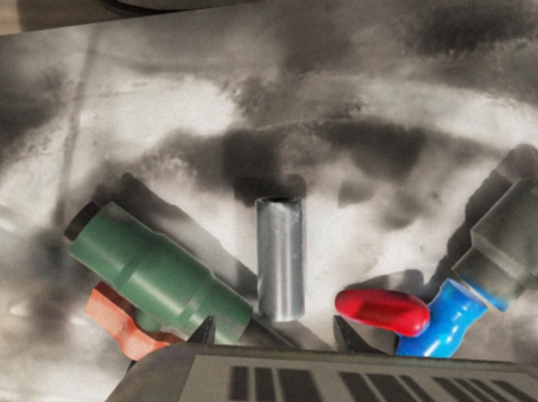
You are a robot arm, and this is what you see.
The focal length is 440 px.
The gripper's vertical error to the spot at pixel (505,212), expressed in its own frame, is 0.029 m up.
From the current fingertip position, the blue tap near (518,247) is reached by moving 0.113 m right, 0.017 m up and 0.033 m forward.
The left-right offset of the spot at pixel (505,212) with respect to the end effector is 0.112 m right.
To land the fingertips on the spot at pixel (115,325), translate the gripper 0.080 m left, 0.031 m down and 0.041 m forward.
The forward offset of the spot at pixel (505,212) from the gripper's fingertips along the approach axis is 0.048 m.
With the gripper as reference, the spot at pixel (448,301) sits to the right.
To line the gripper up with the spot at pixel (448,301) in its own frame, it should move 0.091 m right and 0.019 m down.
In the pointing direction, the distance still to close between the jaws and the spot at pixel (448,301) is 0.046 m.
